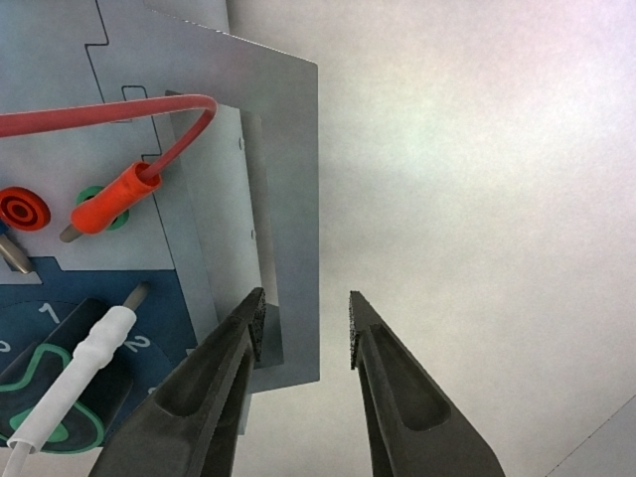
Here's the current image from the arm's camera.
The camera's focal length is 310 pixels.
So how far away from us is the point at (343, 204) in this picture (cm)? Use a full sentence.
The estimated depth of the point at (343, 204) from the camera is 17.6cm.

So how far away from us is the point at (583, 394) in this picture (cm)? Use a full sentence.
The estimated depth of the point at (583, 394) from the camera is 26.6cm.

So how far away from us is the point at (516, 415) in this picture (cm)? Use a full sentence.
The estimated depth of the point at (516, 415) from the camera is 28.3cm.

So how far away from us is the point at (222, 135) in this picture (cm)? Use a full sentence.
The estimated depth of the point at (222, 135) from the camera is 11.8cm.

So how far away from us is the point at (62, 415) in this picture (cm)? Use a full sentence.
The estimated depth of the point at (62, 415) from the camera is 6.5cm.

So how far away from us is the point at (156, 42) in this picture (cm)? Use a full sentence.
The estimated depth of the point at (156, 42) from the camera is 6.9cm.

